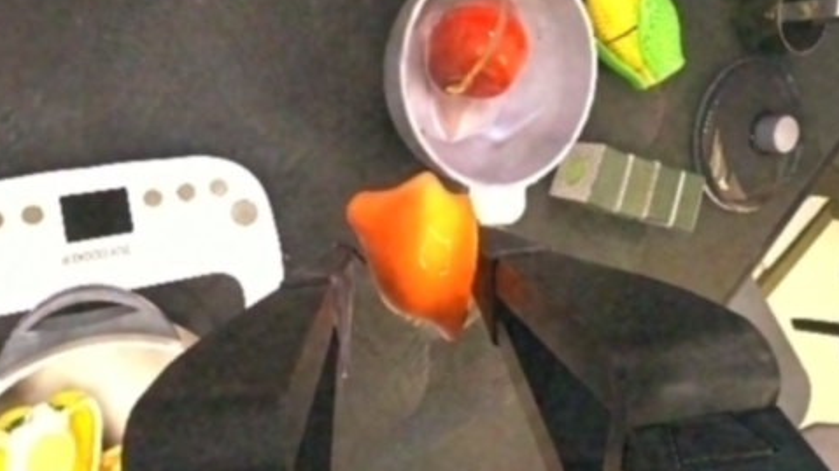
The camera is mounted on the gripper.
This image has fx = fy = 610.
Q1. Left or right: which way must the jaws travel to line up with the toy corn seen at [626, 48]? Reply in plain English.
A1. Looks like right.

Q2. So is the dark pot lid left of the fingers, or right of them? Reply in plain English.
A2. The dark pot lid? right.

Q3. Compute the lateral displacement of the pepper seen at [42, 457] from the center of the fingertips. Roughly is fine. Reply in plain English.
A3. Maybe 5 inches left.

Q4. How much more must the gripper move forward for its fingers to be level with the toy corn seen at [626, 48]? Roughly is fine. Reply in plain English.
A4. I'd say 9 inches.

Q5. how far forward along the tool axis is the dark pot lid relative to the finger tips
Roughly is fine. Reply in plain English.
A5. Approximately 10 inches.

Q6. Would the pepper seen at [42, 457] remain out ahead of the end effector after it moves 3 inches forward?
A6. no

